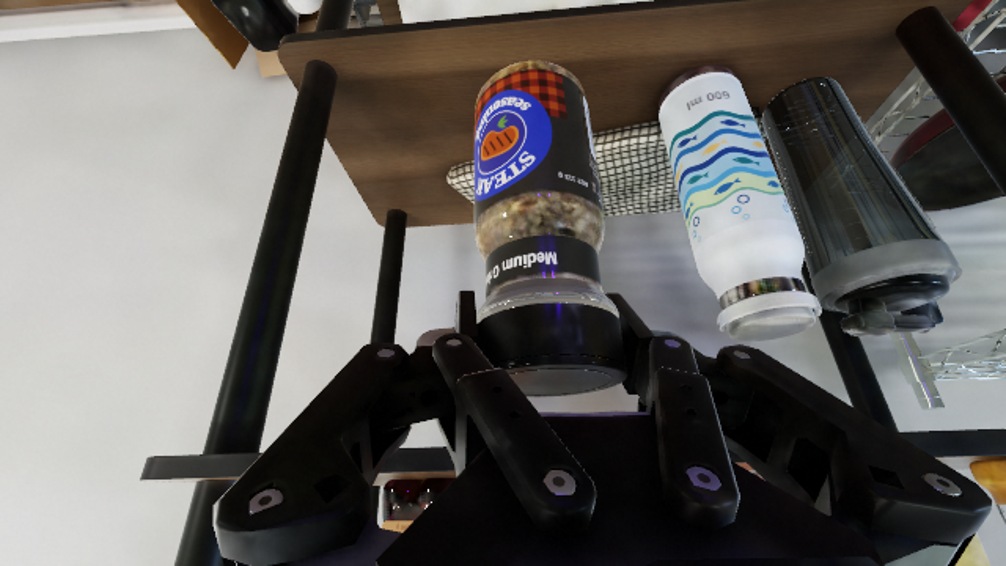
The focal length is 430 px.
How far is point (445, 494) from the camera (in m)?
0.08
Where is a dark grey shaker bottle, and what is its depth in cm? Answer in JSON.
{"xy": [837, 156], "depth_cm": 37.3}
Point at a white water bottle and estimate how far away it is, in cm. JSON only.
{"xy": [704, 110], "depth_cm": 37.8}
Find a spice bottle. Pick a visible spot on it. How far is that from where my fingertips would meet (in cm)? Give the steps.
Where the fingertips would meet: at (537, 312), depth ≈ 17.3 cm
Spice bottle: at (544, 131), depth ≈ 16.0 cm
Forward = object depth - fingertip depth = 16.0 - 17.3 = -1.3 cm
Right of the fingertips ≈ 0.2 cm
Down from the fingertips ≈ -6.9 cm
Distance = √(forward² + right² + down²) = √((-1.3)² + 0.2² + (-6.9)²) = 7.0 cm
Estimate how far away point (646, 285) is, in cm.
66.9
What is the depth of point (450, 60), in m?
0.39
